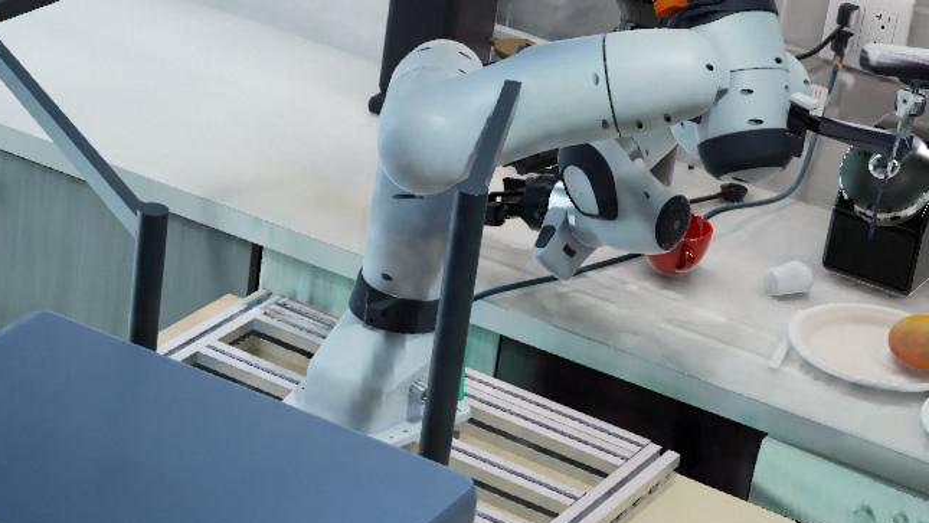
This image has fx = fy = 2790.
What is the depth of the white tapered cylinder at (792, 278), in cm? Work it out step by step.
Actual size ~ 6.3 cm
Edges: (765, 287), (812, 272)
Size in pixels = sqrt((812 - 765)**2 + (287 - 272)**2) = 49 px
Depth = focal length * actual size / size in pixels = 2790 * 6.3 / 49 = 358.7 cm
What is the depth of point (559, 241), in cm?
341.6
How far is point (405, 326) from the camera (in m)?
3.000
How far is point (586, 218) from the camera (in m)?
3.389
